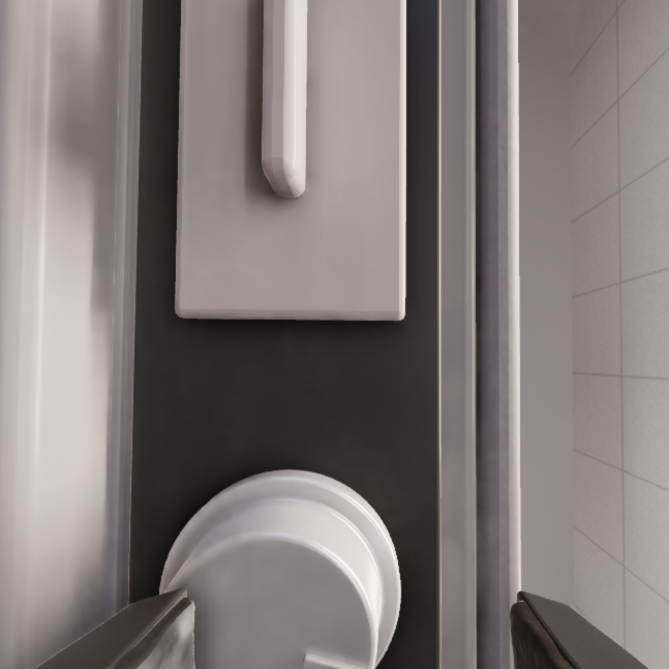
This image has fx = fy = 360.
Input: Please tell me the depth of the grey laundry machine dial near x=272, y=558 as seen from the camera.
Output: 6.2 centimeters
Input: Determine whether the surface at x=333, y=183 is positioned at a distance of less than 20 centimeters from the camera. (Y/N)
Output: Y
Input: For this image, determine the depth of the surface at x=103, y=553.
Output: 8.5 centimeters
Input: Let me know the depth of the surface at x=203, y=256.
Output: 8.3 centimeters
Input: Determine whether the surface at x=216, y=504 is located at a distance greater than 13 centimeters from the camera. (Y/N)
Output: N
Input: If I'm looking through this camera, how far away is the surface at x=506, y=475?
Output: 7.7 centimeters
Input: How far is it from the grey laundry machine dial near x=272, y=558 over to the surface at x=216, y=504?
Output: 2.0 centimeters
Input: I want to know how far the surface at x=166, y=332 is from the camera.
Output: 8.7 centimeters
